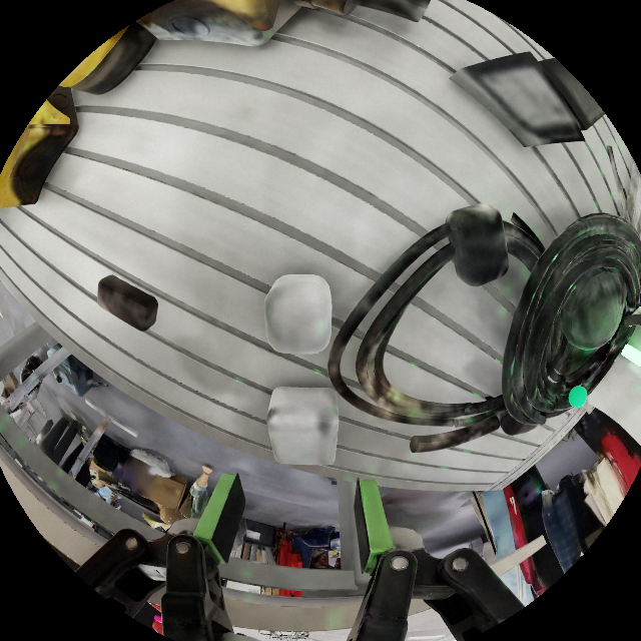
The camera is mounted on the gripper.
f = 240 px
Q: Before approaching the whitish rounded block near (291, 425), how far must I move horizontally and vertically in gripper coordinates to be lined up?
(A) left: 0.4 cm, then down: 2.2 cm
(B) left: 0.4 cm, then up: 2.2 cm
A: B
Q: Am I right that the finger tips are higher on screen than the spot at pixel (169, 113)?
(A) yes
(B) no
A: B
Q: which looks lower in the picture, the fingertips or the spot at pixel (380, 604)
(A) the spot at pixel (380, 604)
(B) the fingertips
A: A
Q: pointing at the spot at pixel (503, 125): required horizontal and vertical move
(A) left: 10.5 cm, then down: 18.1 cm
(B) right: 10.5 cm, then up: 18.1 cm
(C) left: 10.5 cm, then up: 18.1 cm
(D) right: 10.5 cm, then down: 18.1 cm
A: B
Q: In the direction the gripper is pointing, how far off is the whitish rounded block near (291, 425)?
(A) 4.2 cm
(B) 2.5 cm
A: B
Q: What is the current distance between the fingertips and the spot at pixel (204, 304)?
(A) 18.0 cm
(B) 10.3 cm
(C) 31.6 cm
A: B
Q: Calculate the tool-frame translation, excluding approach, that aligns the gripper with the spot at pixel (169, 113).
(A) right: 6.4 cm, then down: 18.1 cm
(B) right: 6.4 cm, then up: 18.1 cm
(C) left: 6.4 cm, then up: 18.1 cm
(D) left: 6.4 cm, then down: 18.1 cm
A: C
